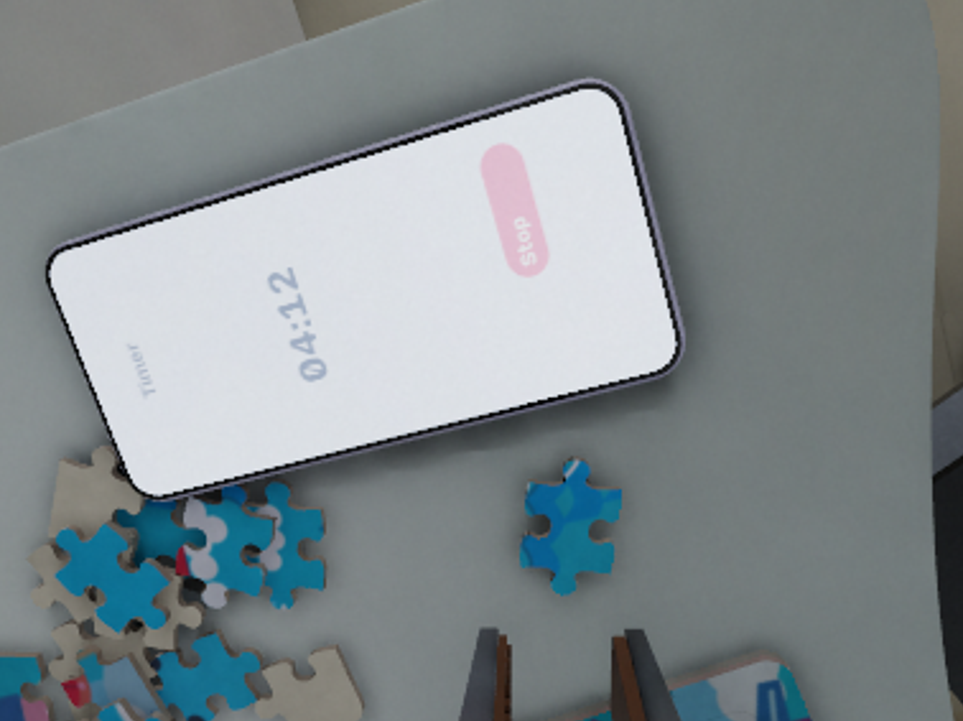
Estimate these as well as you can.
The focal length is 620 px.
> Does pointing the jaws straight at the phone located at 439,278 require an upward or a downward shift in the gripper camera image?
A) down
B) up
B)
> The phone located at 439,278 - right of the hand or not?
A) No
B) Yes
A)
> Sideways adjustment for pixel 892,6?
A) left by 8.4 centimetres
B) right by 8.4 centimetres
B)
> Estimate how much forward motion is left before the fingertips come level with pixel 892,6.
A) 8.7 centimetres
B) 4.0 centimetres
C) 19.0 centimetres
B)
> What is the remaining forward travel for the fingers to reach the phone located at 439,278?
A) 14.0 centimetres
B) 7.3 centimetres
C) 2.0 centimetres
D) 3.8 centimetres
D)
